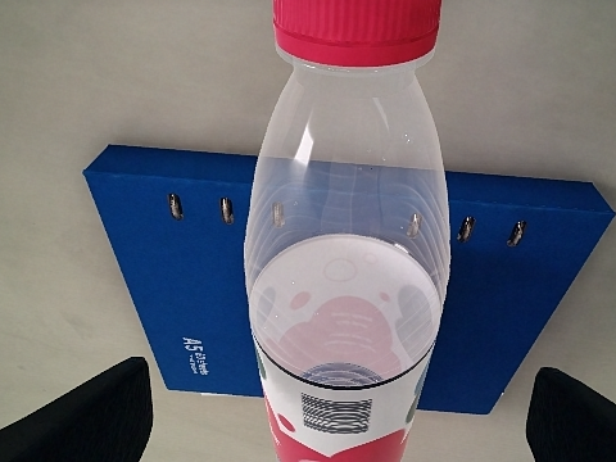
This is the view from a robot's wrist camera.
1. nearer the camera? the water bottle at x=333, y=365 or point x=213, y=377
water bottle at x=333, y=365
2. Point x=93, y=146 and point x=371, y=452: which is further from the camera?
point x=93, y=146
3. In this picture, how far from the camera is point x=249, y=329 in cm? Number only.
21.4
